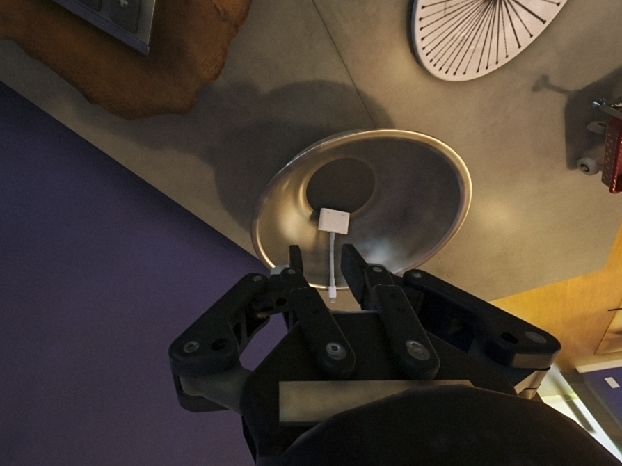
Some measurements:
Seen from the wrist camera, the white video adapter is offset from the fingertips by 0.044 m to the right.
The distance from the fingertips to the point at (375, 181) is 0.146 m.
The in-plane displacement between the gripper axis and the point at (591, 186) amounts to 0.347 m to the right and 0.029 m up.
Measured against the claw, the point at (131, 259) lies left.
In the wrist camera image, pointing straight at the point at (131, 259) requires the gripper to move down.
The estimated depth of the white video adapter from the camera is 0.288 m.
